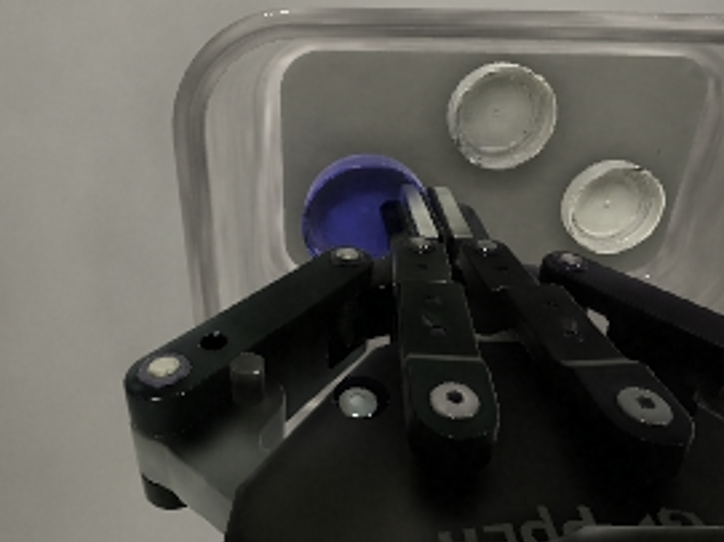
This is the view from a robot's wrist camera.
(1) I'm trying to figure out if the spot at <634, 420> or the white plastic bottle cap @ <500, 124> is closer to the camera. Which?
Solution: That would be the spot at <634, 420>.
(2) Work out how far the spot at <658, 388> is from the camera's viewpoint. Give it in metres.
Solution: About 0.078 meters from the camera.
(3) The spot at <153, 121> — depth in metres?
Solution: 0.164 meters or so.
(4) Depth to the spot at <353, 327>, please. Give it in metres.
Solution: Its depth is about 0.121 meters.
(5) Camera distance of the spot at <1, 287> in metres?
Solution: Approximately 0.190 meters.
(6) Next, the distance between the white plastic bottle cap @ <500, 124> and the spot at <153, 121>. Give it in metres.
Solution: I'd say 0.112 meters.
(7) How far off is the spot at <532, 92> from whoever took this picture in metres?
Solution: The depth is 0.163 meters.
